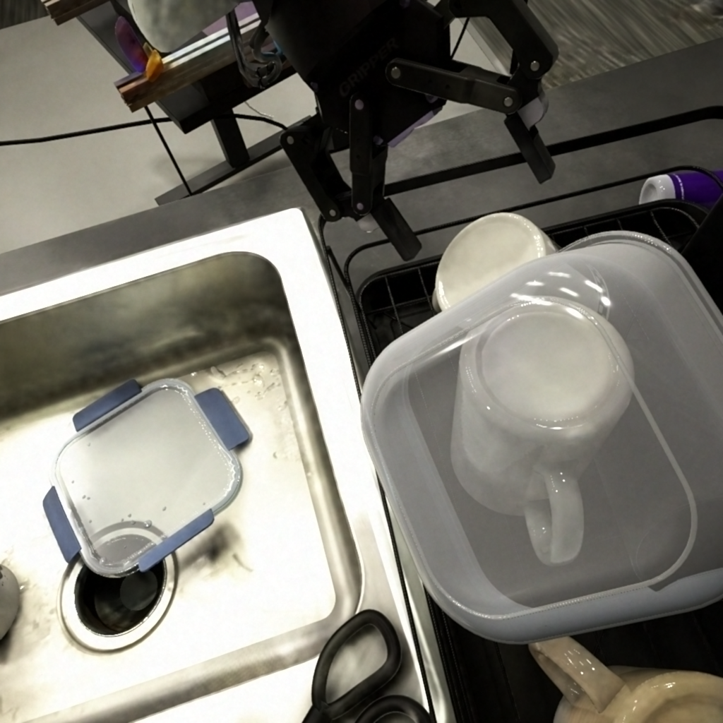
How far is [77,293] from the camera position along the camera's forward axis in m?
0.53

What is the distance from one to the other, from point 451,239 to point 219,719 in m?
0.41

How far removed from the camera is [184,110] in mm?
656

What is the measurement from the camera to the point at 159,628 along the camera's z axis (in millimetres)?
503

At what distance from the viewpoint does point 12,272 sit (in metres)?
0.56

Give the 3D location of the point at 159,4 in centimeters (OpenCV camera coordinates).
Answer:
(-8.8, -15.6, 24.2)

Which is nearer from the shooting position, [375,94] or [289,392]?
[375,94]

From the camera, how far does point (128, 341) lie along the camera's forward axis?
0.61m

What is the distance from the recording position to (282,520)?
0.53 meters

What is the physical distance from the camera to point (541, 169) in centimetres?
28.3

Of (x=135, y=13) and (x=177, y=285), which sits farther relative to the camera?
(x=177, y=285)

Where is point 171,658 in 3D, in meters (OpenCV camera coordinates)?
(-0.166, 0.259, 0.485)

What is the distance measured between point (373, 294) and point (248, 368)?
226 millimetres

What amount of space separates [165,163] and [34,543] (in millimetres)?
1681

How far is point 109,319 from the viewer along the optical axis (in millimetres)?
568

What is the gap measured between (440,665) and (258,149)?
1.75 meters

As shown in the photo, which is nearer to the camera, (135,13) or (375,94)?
(135,13)
